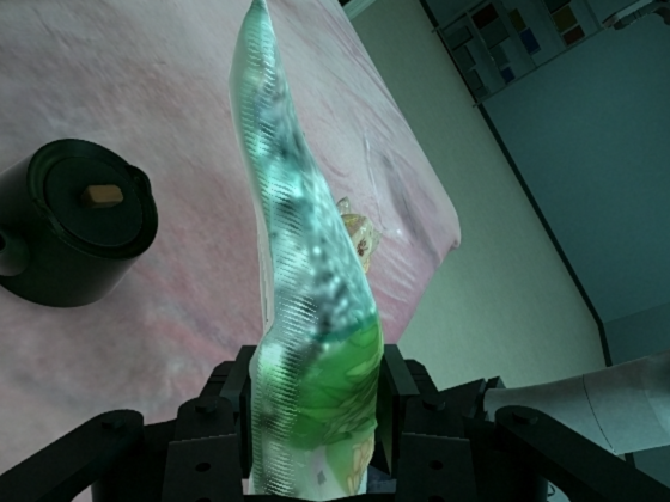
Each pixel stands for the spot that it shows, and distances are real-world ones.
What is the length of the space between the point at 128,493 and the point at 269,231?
0.06 m

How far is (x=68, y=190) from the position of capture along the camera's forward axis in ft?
0.91

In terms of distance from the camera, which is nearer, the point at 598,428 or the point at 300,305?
the point at 300,305

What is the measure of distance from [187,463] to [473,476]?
0.05 meters

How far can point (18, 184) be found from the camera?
10.14 inches

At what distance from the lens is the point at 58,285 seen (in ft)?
0.91

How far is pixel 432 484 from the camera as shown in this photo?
77mm

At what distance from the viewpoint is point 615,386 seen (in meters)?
0.66

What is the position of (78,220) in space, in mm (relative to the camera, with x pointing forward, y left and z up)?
(273, 144, 17)

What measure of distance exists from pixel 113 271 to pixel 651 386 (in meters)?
0.65

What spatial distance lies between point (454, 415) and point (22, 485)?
8.3 cm

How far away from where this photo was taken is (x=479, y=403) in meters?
0.77

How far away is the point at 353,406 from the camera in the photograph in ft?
0.45

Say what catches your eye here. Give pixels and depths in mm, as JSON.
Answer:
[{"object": "dark lid", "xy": [105, 219], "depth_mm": 289}, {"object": "black teapot", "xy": [18, 230], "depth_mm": 258}]

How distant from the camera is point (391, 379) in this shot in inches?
5.00

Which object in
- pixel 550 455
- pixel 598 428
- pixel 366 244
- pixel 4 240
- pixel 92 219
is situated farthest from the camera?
pixel 598 428

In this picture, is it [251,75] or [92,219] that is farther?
[92,219]

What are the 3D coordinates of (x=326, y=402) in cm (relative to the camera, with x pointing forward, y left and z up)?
(12.6, 0.2, -3.9)
